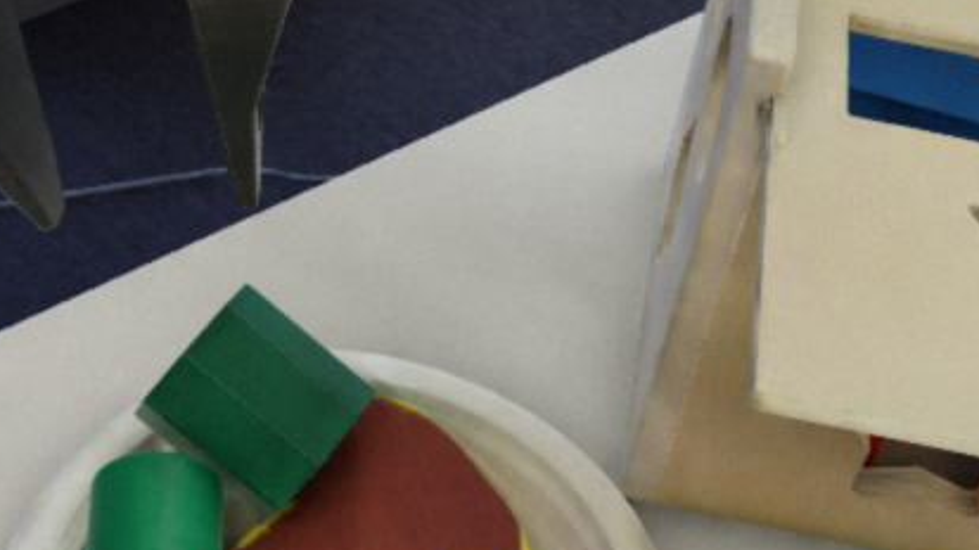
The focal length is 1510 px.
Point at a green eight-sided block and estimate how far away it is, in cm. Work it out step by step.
Location: (283, 394)
Edges: (187, 346), (324, 460)
Apparent size = √((324 - 187)² + (460 - 346)²) = 178 px
Physical size ≈ 4.0 cm
Depth = focal length × physical size / apparent size = 1510 × 4.0 / 178 = 33.9 cm
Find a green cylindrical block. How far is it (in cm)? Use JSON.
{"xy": [171, 508], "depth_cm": 32.8}
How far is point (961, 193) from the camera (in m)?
0.280
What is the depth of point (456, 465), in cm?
36.6
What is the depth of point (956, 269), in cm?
26.5
